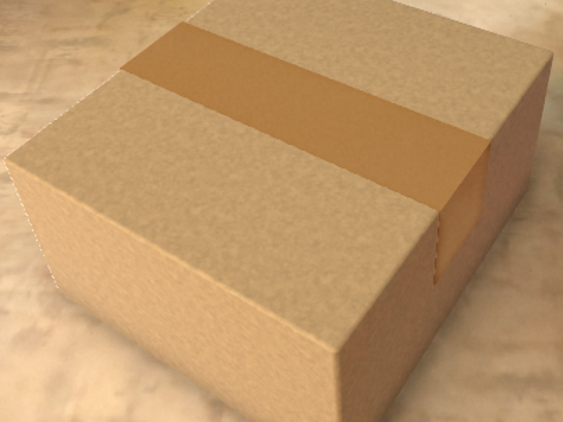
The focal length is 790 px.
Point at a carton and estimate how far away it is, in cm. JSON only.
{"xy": [333, 231], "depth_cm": 31.0}
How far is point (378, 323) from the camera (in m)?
0.298
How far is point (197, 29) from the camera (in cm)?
42.1
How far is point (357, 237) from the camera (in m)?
0.307
